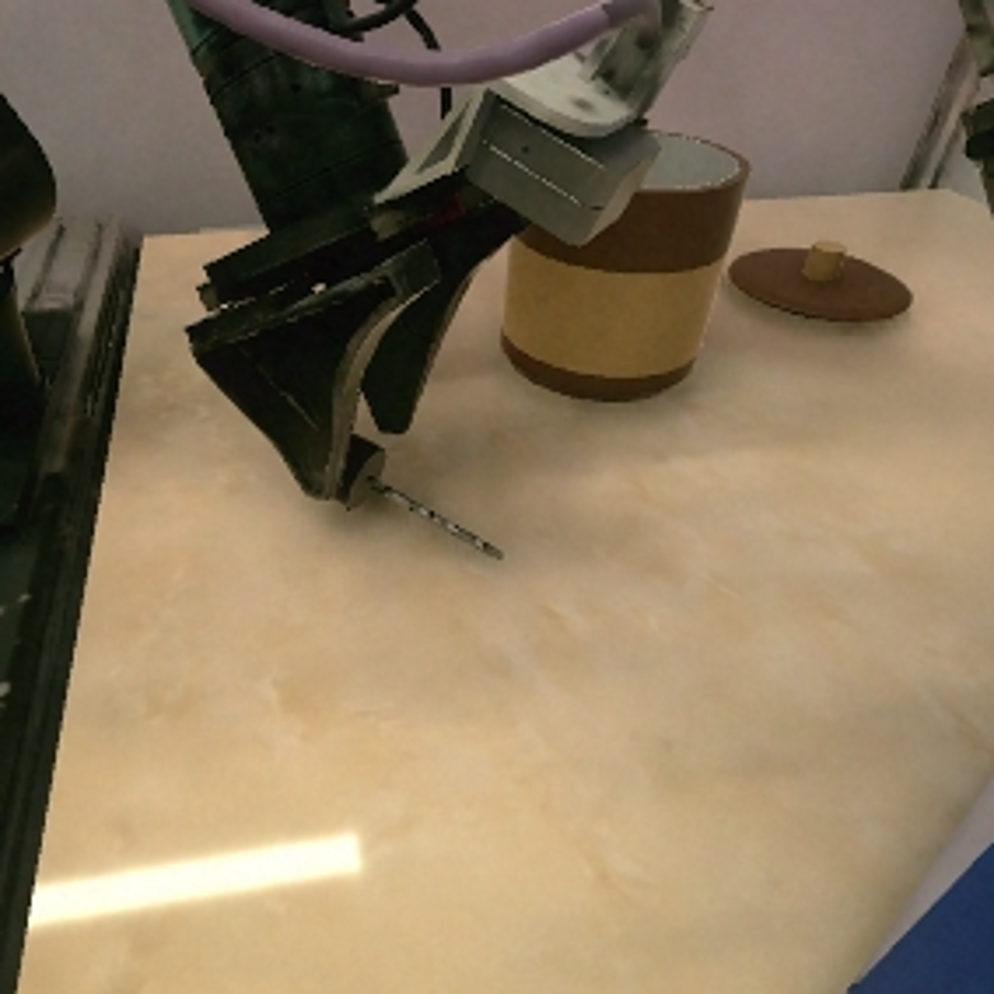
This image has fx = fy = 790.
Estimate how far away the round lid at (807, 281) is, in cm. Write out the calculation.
Real size ≈ 11.1 cm
Endpoints: (732, 281), (902, 281)
Size in the image = 902 - 732 = 170 px
Depth = focal length · real size / size in the image = 790 · 11.1 / 170 = 51.6 cm
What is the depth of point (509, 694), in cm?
27.6
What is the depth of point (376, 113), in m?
0.26
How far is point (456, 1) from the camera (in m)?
0.60
